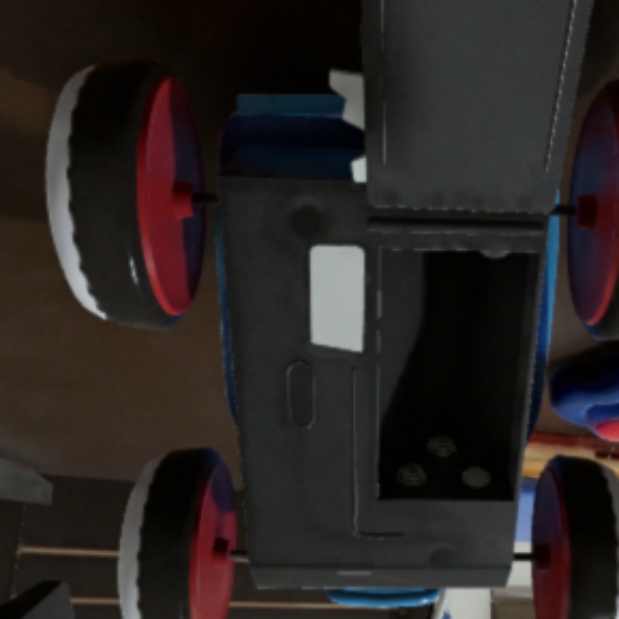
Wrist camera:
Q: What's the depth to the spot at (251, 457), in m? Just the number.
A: 0.17
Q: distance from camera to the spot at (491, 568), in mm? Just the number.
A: 173
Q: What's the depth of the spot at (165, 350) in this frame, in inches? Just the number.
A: 14
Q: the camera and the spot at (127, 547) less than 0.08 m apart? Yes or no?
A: no
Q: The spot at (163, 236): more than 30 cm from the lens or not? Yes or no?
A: no
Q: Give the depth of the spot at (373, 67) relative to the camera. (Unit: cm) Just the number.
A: 13
